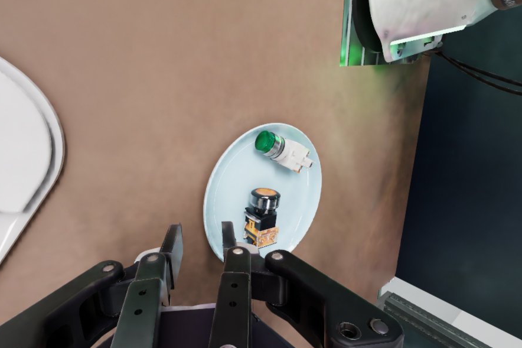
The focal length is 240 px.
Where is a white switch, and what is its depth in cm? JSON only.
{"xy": [286, 155], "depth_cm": 28.1}
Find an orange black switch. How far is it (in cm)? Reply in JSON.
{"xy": [260, 233], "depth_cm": 28.4}
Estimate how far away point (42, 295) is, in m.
0.21
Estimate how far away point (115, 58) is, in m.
0.20
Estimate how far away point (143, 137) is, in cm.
22.0
